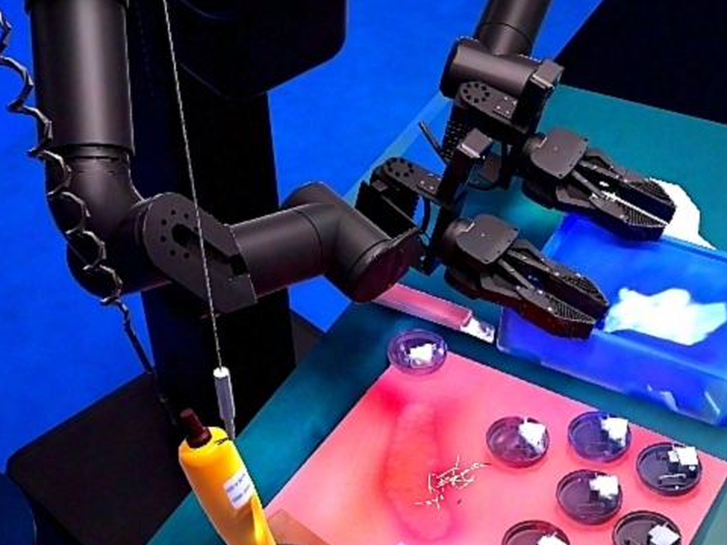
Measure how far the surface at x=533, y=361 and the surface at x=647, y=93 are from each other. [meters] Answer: About 0.56 metres.
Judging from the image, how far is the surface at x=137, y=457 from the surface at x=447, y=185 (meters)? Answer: About 0.92 metres.
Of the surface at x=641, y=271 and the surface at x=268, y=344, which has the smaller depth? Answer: The surface at x=641, y=271.
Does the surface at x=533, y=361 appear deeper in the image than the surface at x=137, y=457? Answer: Nope.
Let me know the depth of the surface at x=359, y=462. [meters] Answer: About 1.41 metres.
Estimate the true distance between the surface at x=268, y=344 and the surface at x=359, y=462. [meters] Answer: About 0.59 metres.
